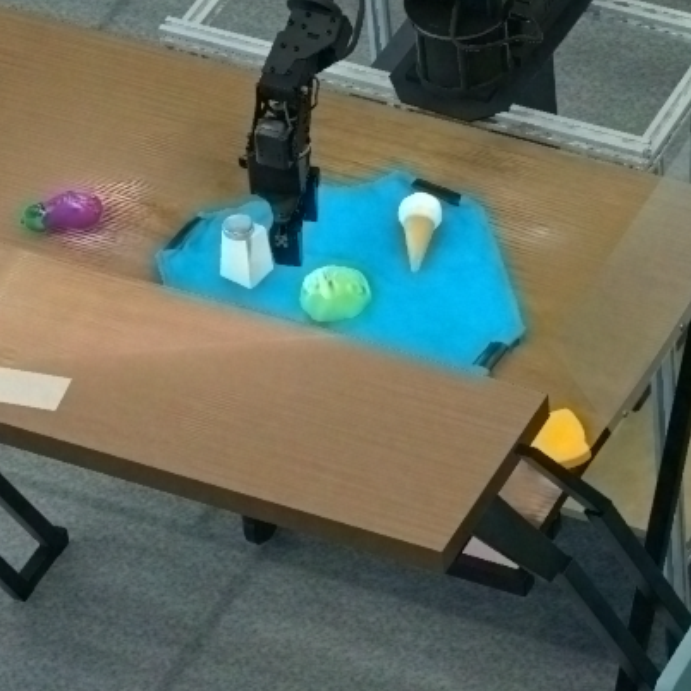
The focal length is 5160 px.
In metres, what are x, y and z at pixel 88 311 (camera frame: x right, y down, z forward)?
(-0.217, -0.028, 4.367)

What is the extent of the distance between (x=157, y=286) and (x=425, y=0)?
0.486 m

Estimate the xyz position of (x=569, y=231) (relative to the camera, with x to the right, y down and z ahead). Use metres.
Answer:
(0.200, -0.102, 4.589)

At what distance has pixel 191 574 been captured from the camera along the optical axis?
210.08 inches

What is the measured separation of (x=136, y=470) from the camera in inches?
166.56

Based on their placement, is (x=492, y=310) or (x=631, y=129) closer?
(x=492, y=310)

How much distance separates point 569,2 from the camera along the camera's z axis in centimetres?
483.3

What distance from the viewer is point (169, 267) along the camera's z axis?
180.22 inches

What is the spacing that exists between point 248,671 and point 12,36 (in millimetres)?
751

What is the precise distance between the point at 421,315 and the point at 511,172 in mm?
206

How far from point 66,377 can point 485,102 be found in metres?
0.615

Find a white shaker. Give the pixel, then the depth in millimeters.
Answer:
(250, 267), 4547 millimeters

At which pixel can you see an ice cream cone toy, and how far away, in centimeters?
(418, 214), 457.1 centimeters

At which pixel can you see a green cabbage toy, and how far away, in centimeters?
(322, 298), 451.3 centimeters

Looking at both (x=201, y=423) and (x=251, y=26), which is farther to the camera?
(x=251, y=26)

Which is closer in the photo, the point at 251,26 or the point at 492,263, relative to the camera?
the point at 492,263

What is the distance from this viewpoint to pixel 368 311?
4.524 meters

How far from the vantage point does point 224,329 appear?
4.337 meters

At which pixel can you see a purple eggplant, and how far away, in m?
(47, 214), 4.631 m

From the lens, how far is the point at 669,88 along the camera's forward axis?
5.858 m

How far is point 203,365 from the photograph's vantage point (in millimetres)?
4306
